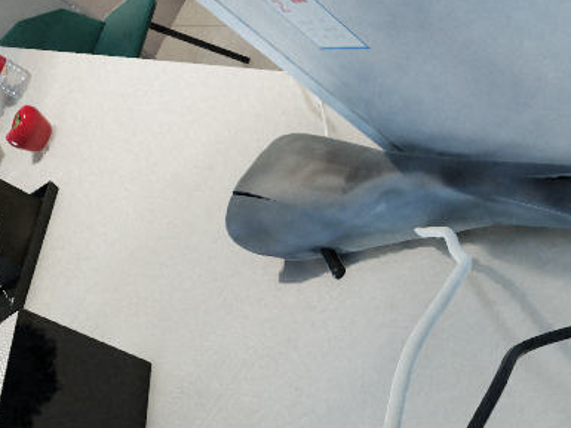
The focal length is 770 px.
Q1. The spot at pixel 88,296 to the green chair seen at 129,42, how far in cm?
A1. roughly 168 centimetres

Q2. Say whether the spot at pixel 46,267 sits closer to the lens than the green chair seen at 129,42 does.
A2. yes

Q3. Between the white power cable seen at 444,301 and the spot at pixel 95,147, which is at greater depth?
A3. the spot at pixel 95,147

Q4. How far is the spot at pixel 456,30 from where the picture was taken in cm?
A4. roughly 37 centimetres

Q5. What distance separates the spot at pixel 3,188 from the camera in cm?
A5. roughly 111 centimetres

